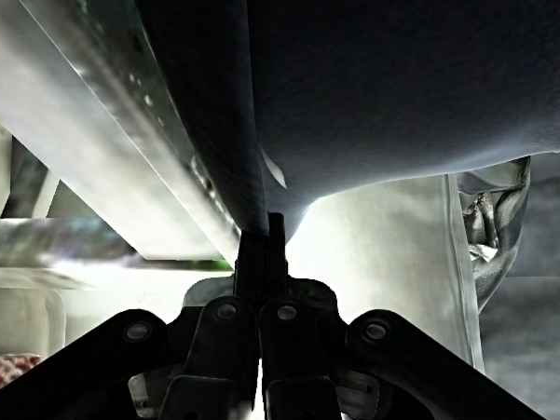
(1) The surface at x=213, y=116 nearer to the lens than the surface at x=491, y=94?
Solution: Yes
(2) What distance is the surface at x=464, y=142 from the camera at, in cm? Reply in plain English.
Solution: Roughly 15.4 centimeters from the viewpoint.
(3) Is the surface at x=272, y=264 located more distant from the camera compared to the surface at x=303, y=243?
Solution: No
(4) How far away from the viewer does the surface at x=287, y=80 sit, in cm? Reply in plain English.
Solution: Estimated at 11.8 centimeters.
(5) If you stretched a string from the surface at x=272, y=133 straight to the surface at x=464, y=142, how long would it be, in cm? Reply in plain English.
Solution: Roughly 5.6 centimeters.
(6) Could you estimate how far the surface at x=272, y=133 is from the camera, in cm? Reply in plain English.
Solution: It's about 13.4 centimeters away.
(7) how far away is the surface at x=303, y=243 from the surface at x=272, y=264
Give it in cm. Reply in plain English.
Solution: Looks like 28.1 centimeters.
